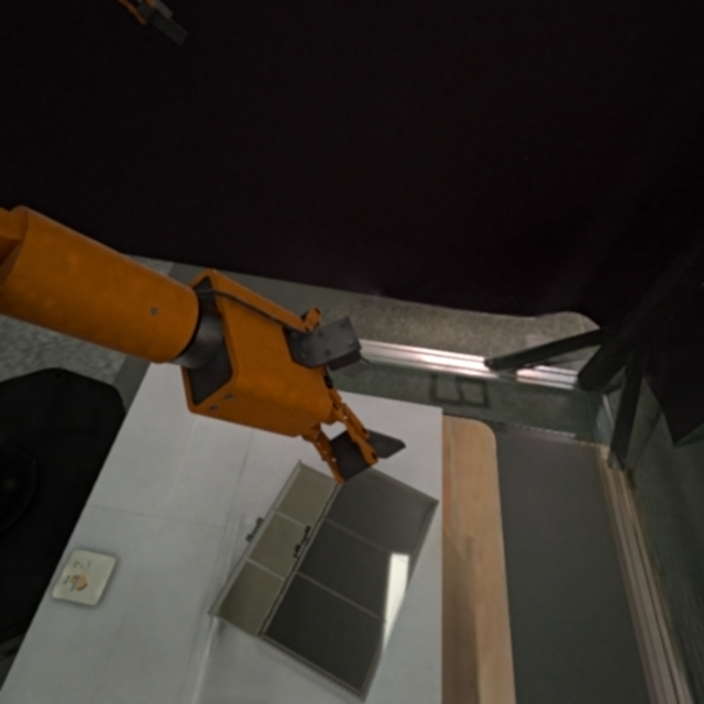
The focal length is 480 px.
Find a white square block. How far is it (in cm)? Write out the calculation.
Location: (81, 573)
Endpoints: (64, 568), (105, 586)
Apparent span = √((105 - 64)² + (586 - 568)²) = 45 px
True span ≈ 5.8 cm
Distance from the camera = focal length × true span / apparent span = 480 × 5.8 / 45 = 61.9 cm
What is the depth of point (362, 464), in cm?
32.0
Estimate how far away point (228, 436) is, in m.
0.74
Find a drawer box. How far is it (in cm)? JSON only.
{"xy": [343, 581], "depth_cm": 54.4}
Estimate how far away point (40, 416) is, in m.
0.94
